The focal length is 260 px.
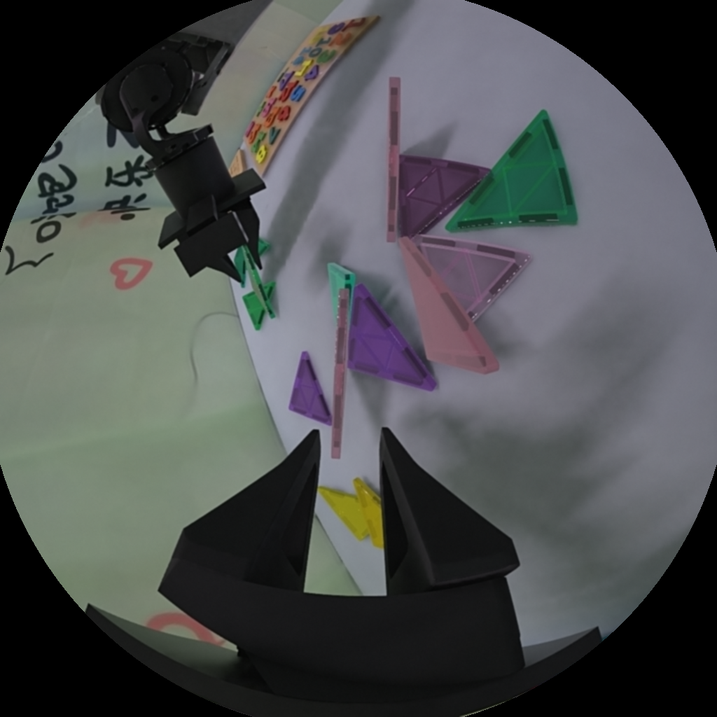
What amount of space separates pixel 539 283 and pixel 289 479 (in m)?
0.13

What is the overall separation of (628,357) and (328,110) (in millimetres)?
324

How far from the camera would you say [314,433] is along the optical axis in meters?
0.10

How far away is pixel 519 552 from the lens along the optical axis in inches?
4.04

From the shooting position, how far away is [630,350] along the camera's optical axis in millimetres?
66

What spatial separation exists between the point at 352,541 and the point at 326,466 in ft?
0.29

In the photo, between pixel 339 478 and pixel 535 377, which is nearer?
pixel 535 377

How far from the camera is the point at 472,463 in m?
0.13

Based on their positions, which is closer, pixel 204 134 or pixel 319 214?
pixel 204 134

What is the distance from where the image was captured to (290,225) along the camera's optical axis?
0.24 meters

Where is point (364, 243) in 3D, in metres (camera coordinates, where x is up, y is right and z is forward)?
(0.082, 0.004, 0.171)

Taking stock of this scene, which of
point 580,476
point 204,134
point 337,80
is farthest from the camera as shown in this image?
point 337,80

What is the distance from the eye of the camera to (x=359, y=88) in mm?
150

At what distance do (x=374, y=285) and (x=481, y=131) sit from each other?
4.94 inches

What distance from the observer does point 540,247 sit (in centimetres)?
9.2

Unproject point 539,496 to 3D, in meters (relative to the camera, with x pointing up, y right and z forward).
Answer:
(-0.073, 0.096, 0.099)

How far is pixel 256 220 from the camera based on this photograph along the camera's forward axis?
0.619 feet
